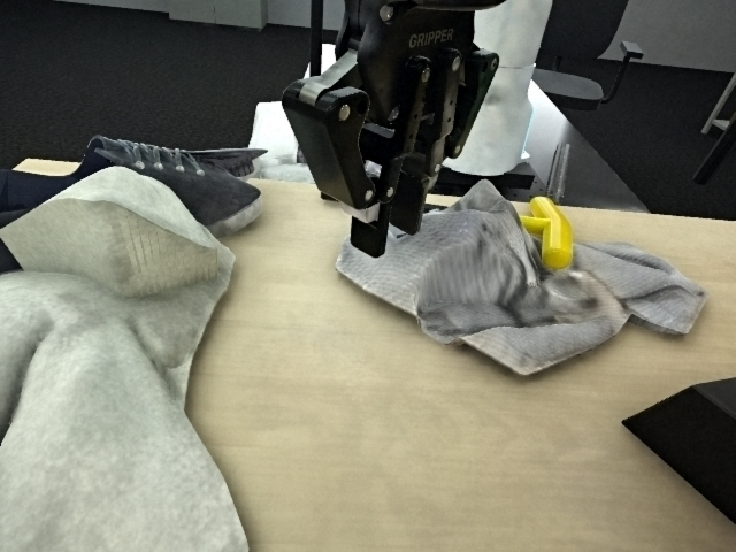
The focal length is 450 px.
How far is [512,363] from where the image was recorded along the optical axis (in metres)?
0.268

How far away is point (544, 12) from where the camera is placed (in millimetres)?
539

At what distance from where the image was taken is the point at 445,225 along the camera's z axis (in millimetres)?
309

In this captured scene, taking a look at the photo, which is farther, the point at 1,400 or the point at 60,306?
the point at 60,306

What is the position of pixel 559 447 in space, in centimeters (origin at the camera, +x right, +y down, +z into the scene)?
(10.2, 9.1, 24.1)

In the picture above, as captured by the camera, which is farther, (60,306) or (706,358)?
(706,358)

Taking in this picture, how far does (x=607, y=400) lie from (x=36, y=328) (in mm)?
309

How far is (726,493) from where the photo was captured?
0.714 feet

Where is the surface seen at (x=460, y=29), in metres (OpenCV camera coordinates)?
(0.043, -0.115, 0.212)

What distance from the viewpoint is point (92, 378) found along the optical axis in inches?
7.85

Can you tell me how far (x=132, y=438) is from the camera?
0.197 metres

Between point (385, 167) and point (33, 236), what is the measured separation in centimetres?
19.5

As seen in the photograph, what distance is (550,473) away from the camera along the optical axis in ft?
0.751

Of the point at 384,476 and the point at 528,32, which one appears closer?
the point at 384,476

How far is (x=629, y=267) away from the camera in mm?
340

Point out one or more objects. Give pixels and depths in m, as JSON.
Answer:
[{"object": "large yellow hex key", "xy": [558, 255], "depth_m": 0.320}, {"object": "grey cloth", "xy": [565, 313], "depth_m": 0.321}]

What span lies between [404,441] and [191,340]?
0.434 ft

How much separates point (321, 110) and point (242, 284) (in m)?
0.177
